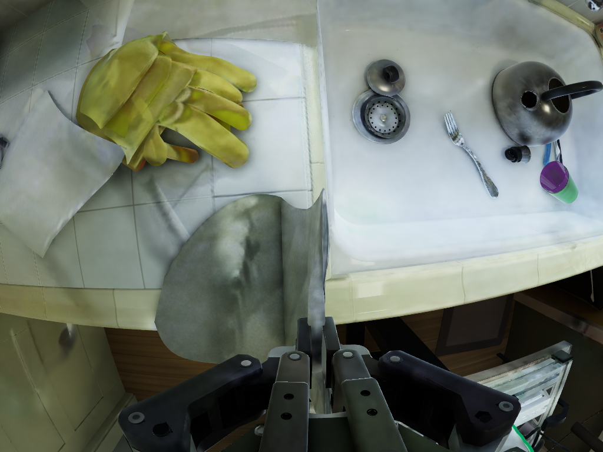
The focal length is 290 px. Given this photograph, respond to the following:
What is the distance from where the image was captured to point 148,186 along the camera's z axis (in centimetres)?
31.7

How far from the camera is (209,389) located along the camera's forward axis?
8.3cm

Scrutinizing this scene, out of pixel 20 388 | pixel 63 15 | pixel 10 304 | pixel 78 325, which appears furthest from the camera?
pixel 78 325

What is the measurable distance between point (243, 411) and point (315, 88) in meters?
0.33

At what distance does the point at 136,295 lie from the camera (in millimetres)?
326

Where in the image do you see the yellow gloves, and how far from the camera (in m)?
(163, 94), 0.260 m

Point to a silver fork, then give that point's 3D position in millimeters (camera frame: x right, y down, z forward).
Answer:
[491,187], at (400, -81, 515)

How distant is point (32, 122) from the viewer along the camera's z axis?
285mm

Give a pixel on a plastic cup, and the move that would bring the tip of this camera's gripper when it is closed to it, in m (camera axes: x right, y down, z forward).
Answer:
(549, 180), offset (0.597, -0.171, 0.363)

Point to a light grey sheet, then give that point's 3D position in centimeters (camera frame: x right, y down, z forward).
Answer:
(47, 152), at (-34.7, -10.1, 27.9)

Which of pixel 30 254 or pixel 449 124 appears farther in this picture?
pixel 449 124

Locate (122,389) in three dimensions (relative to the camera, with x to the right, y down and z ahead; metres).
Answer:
(-1.062, 0.975, 1.295)

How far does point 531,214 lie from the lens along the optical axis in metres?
0.50

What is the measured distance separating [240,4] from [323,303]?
0.37 m

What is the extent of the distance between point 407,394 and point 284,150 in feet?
0.91

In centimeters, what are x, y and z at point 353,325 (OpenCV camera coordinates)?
(22.1, 42.8, 117.7)

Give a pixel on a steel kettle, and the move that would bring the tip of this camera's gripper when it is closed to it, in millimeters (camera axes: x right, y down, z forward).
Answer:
(525, 110), offset (426, -284, 258)

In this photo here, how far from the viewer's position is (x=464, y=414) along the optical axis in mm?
65

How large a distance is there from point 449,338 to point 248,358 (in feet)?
5.24

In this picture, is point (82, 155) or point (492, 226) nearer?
point (82, 155)

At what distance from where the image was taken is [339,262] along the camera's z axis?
0.36m

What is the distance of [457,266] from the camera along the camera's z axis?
34.4 cm

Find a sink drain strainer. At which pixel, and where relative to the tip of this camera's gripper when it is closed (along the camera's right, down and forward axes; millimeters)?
(387, 122), offset (156, -258, 358)
